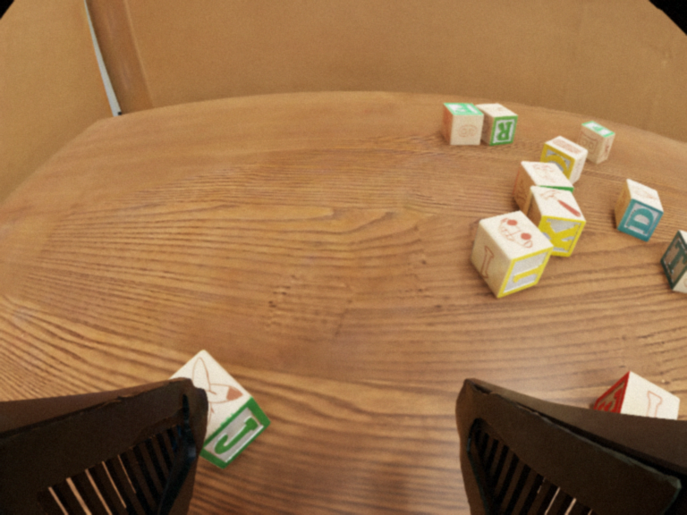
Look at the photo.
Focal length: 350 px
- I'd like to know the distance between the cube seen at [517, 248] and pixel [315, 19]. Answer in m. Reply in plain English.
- Estimated: 0.392 meters.
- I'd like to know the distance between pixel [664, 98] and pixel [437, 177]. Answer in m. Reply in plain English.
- Estimated: 0.413 meters.
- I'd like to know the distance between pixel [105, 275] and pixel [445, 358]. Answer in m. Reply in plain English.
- Estimated: 0.219 meters.
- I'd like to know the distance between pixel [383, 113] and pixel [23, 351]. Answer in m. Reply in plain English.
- Estimated: 0.387 meters.
